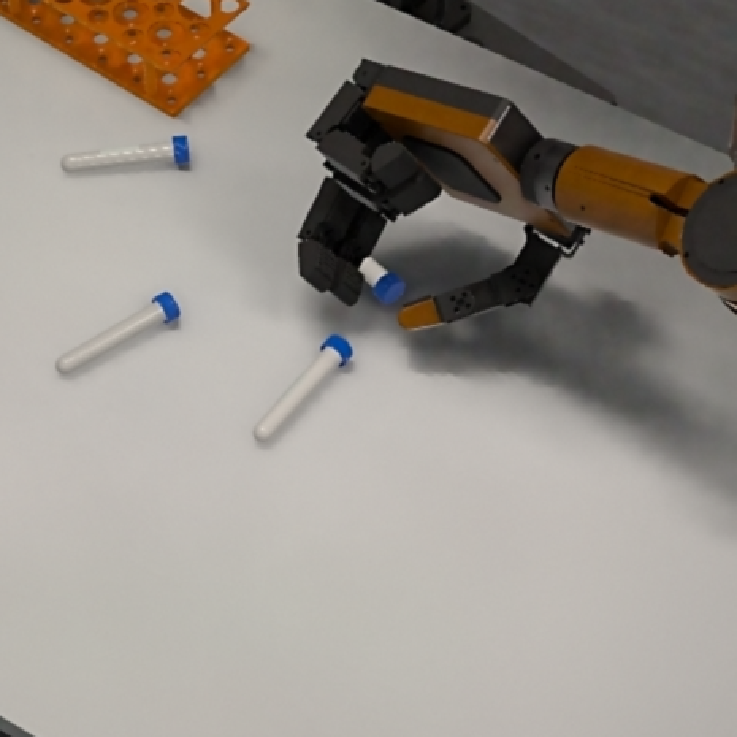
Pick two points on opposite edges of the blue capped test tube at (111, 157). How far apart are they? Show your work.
Physical size ≈ 8.9 cm
Edge pixels: (60, 164), (174, 150)
Apparent size = √((174 - 60)² + (164 - 150)²) = 115 px
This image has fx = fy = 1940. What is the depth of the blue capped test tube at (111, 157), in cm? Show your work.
Depth = focal length × physical size / apparent size = 1940 × 8.9 / 115 = 150.1 cm
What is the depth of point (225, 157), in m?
1.522
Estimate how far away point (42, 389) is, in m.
1.398
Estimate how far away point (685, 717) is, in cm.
124.1
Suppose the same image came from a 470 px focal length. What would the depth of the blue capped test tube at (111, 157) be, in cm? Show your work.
Depth = focal length × physical size / apparent size = 470 × 8.9 / 115 = 36.4 cm
